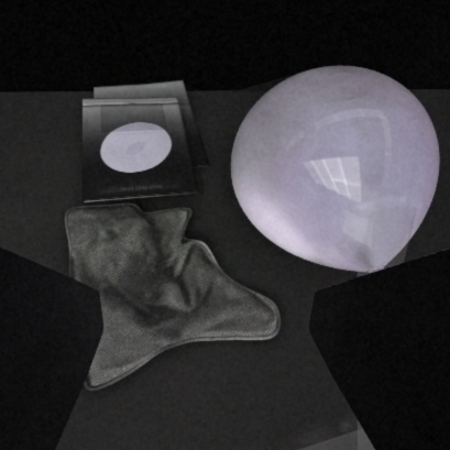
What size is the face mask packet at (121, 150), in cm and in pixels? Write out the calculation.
Actual size ≈ 12.5 cm
Endpoints: (82, 154), (188, 146)
Size in the image = √((188 - 82)² + (154 - 146)²) = 106 px
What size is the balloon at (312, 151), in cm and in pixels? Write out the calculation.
Actual size ≈ 15.4 cm
Endpoints: (245, 117), (427, 209)
Size in the image = √((427 - 245)² + (209 - 117)²) = 204 px
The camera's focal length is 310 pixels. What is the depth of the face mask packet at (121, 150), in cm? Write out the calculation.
Distance from the camera = focal length · actual size / size in the image = 310 · 12.5 / 106 = 36.6 cm
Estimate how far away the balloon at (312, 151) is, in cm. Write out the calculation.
Distance from the camera = focal length · actual size / size in the image = 310 · 15.4 / 204 = 23.4 cm
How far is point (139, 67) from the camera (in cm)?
77.2
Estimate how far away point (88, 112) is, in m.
0.40
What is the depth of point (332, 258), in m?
0.24
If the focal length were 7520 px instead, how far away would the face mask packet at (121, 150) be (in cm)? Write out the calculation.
Distance from the camera = focal length · actual size / size in the image = 7520 · 12.5 / 106 = 886.8 cm
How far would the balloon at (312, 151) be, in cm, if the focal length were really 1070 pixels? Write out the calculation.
Distance from the camera = focal length · actual size / size in the image = 1070 · 15.4 / 204 = 80.8 cm
